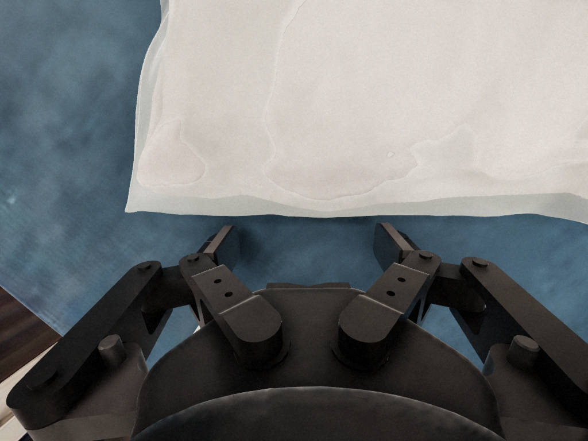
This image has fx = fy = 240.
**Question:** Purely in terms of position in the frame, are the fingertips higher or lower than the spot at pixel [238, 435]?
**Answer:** Higher.

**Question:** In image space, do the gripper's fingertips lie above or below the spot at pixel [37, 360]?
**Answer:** Above.

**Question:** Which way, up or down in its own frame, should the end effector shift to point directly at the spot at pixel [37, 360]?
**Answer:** Down.

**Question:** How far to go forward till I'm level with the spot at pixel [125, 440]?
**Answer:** 2.2cm.

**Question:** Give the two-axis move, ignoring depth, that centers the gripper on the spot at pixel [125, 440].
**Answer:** Left 21.4cm, down 29.0cm.

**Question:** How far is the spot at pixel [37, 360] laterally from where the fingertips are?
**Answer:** Left 31.2cm.

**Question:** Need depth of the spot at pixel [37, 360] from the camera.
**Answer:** 27.8cm.

